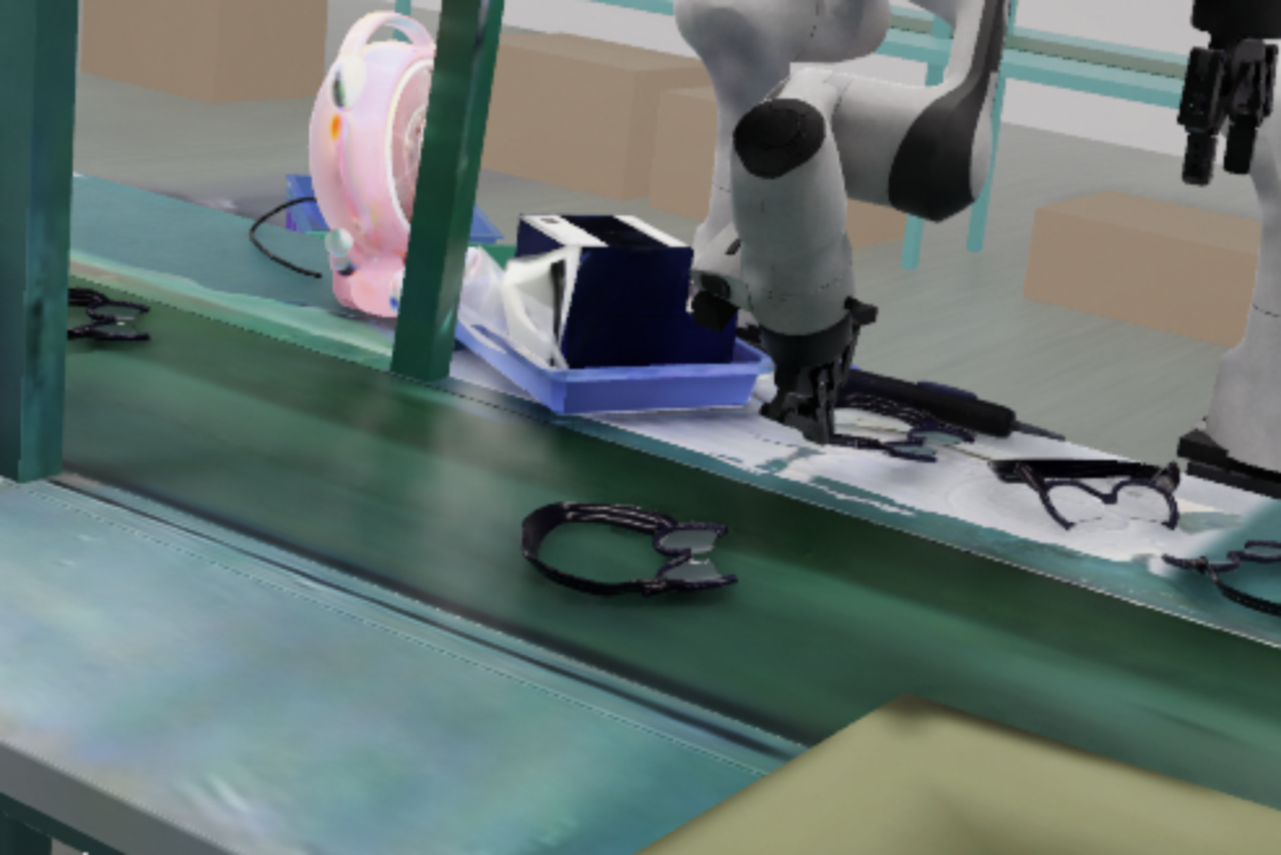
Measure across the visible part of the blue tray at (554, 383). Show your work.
True span ~ 24.2 cm
Edges: (496, 366), (755, 383)
Span in pixels = sqrt((755 - 496)**2 + (383 - 366)**2) = 260 px
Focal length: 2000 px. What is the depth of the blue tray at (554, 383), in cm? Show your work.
Distance from the camera = focal length * true span / span in pixels = 2000 * 24.2 / 260 = 186.2 cm
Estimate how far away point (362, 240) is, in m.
2.008
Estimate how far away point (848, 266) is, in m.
1.553
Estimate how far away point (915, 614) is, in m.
1.429
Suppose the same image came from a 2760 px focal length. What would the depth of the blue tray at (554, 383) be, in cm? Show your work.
Distance from the camera = focal length * true span / span in pixels = 2760 * 24.2 / 260 = 256.9 cm
